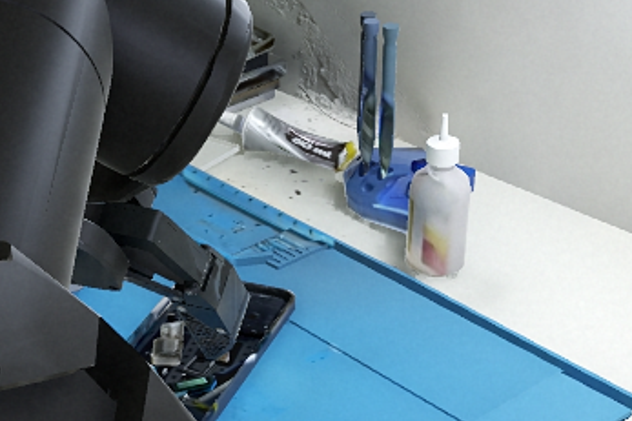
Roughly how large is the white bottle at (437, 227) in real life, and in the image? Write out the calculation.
Real size ≈ 7.0 cm
Edges: (433, 276), (442, 168)
Size in pixels = sqrt((442 - 433)^2 + (276 - 168)^2) = 108 px
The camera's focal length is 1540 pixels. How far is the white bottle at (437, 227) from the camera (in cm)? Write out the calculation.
Distance = focal length * real size / size in pixels = 1540 * 7.0 / 108 = 99.8 cm
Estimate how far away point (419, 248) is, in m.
0.968
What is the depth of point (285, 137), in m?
1.112
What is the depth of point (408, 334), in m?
0.918
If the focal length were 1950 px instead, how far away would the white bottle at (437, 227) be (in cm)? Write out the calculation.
Distance = focal length * real size / size in pixels = 1950 * 7.0 / 108 = 126.4 cm
